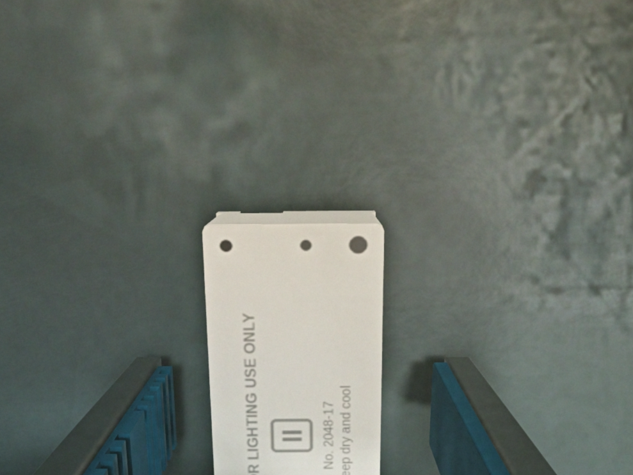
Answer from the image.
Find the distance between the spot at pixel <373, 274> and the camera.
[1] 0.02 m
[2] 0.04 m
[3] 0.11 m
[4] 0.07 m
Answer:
3
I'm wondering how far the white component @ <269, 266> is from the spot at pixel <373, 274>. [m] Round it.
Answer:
0.02 m
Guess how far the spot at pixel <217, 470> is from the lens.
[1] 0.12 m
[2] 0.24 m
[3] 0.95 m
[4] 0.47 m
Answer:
1
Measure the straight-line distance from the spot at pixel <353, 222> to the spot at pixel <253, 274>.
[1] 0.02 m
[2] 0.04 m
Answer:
1
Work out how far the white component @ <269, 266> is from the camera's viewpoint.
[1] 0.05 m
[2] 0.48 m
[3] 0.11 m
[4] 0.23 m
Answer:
3
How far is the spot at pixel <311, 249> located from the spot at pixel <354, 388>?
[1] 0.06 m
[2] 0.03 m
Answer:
2
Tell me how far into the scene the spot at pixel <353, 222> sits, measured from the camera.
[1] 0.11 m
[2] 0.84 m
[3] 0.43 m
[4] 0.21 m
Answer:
1
